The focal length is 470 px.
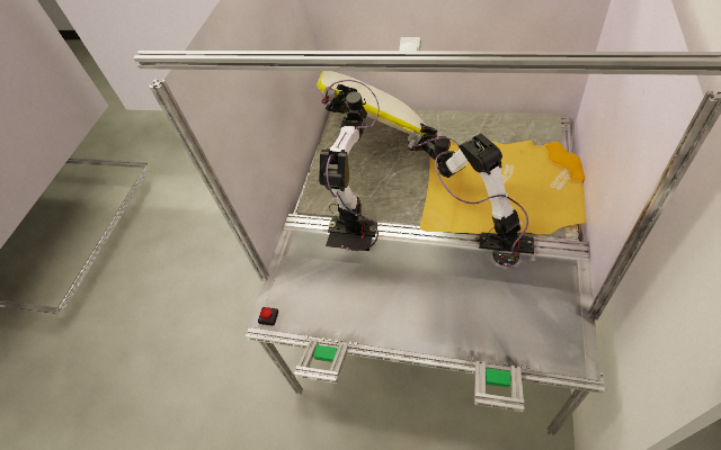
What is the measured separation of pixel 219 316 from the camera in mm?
2664

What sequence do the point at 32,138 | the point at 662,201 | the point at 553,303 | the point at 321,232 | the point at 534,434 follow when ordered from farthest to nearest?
the point at 32,138, the point at 534,434, the point at 321,232, the point at 553,303, the point at 662,201

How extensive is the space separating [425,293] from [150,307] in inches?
70.54

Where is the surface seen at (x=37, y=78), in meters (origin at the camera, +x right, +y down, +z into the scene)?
(-1.603, -0.730, 2.356)

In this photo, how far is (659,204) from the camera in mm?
1131

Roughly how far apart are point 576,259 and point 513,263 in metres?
0.224

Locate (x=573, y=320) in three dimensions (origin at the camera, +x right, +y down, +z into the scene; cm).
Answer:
(72.5, 32.3, 161.0)

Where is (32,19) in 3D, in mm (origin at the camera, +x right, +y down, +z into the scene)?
(-1593, -997, 2301)

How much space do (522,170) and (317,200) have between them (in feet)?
2.933

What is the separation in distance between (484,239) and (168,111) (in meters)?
1.199

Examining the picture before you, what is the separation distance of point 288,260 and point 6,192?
145.8cm

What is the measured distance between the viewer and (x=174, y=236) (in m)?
3.059

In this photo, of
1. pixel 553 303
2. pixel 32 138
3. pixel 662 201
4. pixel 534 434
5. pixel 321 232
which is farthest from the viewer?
pixel 32 138

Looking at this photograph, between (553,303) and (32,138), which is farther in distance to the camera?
(32,138)

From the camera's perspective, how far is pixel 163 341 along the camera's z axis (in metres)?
2.612

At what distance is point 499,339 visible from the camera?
160.1 centimetres

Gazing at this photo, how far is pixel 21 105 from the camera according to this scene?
2.285m

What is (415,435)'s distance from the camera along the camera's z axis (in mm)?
2164

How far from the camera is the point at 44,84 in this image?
2.396 metres

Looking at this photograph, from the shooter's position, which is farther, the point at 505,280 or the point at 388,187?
the point at 388,187

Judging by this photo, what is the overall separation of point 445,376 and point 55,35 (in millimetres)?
2621

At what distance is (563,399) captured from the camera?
7.149ft

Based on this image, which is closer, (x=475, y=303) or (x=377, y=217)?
(x=475, y=303)
